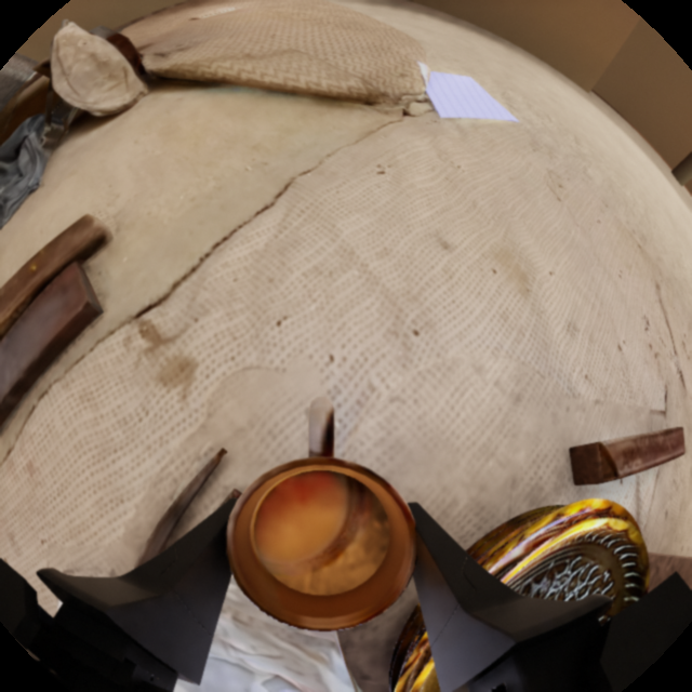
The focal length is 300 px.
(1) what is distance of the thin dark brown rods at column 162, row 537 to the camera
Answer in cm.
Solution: 13.8 cm
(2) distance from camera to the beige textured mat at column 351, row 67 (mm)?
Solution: 324 mm
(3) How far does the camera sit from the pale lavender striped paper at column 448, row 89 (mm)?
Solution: 387 mm
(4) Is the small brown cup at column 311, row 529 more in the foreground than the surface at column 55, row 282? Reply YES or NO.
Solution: YES
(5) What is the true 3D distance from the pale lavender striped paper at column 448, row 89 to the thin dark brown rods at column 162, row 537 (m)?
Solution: 0.695 m
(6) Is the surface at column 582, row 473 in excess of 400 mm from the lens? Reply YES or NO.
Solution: NO
